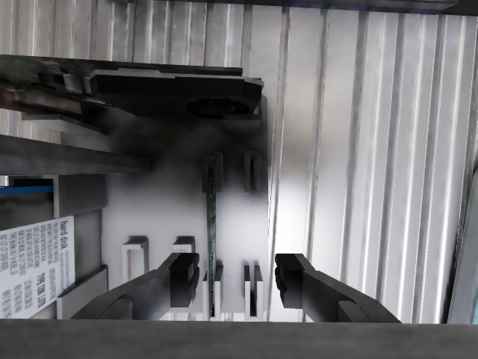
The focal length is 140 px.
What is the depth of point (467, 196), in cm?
15.0
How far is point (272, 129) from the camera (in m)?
0.15
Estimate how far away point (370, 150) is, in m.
0.15
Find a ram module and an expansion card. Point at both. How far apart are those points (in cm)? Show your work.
Ram module: pixel (210, 272), depth ≈ 12.0 cm
Expansion card: pixel (150, 96), depth ≈ 7.3 cm
Difference across the image ≈ 12.4 cm
Depth difference = 12.0 - 7.3 = 4.7 cm
Distance = √(difference across the image² + depth difference²) = √(12.4² + 4.7²) = 13.3 cm
